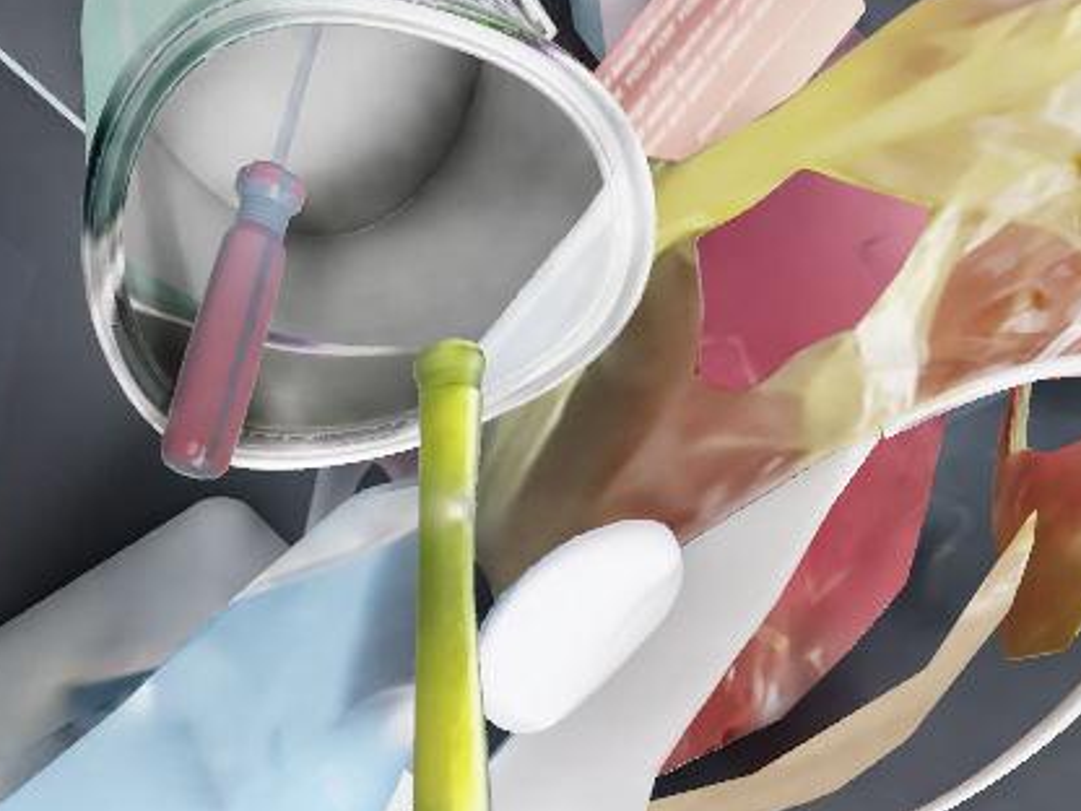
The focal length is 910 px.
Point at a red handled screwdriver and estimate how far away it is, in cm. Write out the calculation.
Pixel: (224, 334)
Edge pixels: (221, 242), (285, 260)
Size in the image = √((285 - 221)² + (260 - 242)²) = 66 px
True size ≈ 1.3 cm
Depth = focal length · true size / size in the image = 910 · 1.3 / 66 = 17.9 cm
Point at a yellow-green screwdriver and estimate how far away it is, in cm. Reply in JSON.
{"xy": [445, 386], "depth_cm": 13.2}
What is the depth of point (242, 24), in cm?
12.9
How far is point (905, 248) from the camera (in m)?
0.290
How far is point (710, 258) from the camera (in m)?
0.270
